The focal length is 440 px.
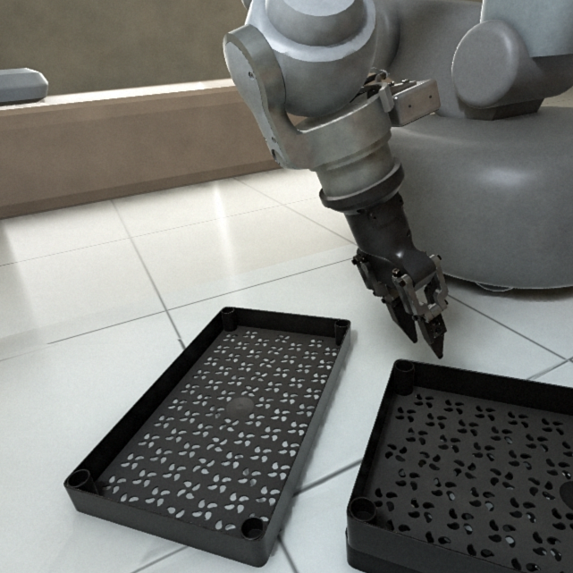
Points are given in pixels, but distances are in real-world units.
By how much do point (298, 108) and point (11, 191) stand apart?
1383mm

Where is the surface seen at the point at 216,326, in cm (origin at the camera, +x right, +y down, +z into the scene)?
(-11.2, 6.5, 71.4)

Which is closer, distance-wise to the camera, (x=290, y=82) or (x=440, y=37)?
(x=290, y=82)

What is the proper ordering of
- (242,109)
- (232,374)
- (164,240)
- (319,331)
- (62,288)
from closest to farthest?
(232,374), (319,331), (62,288), (164,240), (242,109)

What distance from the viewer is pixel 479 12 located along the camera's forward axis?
80.2 cm

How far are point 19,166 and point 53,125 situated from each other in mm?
164

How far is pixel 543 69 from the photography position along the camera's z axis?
0.751 metres

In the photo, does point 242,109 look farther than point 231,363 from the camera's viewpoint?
Yes

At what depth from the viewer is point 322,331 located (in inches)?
27.20

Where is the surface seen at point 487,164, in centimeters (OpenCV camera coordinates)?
(30.1, -18.3, 66.0)

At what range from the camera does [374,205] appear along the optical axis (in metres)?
0.350

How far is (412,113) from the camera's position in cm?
34.4

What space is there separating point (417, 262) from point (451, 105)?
668mm

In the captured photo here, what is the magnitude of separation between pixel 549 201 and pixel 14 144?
1426 mm

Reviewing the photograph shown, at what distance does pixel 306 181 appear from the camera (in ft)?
5.215

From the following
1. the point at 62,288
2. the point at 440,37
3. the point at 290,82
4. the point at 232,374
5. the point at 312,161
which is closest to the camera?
the point at 290,82

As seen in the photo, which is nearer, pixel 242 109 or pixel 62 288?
pixel 62 288

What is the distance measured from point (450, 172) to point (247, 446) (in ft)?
1.668

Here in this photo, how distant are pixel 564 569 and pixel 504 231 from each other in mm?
463

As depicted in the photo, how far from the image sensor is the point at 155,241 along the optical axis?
3.772 feet

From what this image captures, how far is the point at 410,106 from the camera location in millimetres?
341

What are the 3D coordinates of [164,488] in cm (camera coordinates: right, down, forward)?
(-12.8, 21.3, 46.5)

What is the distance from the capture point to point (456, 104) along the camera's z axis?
0.883m
